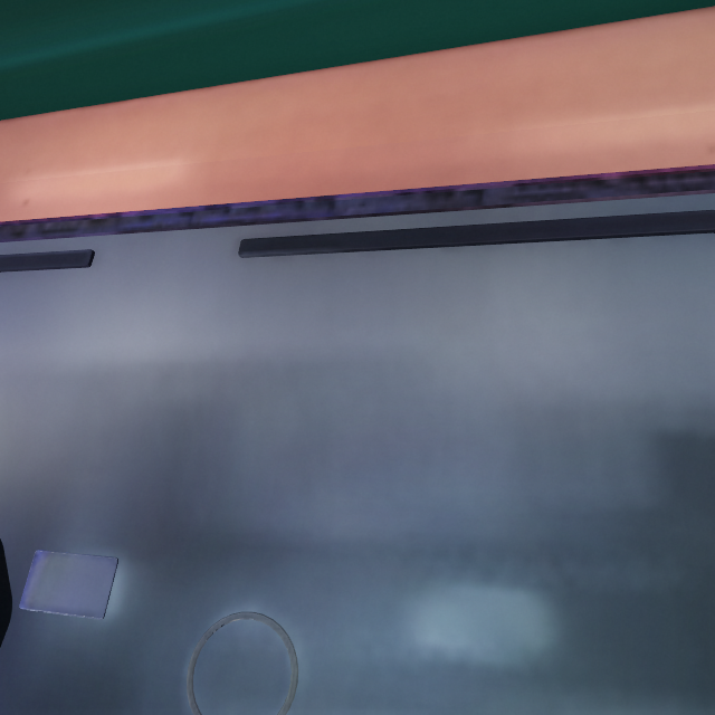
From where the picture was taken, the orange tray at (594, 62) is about 18.5cm away.
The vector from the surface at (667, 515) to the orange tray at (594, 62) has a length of 10.8cm.
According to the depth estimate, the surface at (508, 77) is 19.2cm from the camera.
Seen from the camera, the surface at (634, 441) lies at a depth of 14.5cm.
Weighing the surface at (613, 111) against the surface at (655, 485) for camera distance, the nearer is the surface at (655, 485).
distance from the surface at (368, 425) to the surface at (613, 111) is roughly 9.0cm
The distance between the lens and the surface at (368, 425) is 16.3cm.
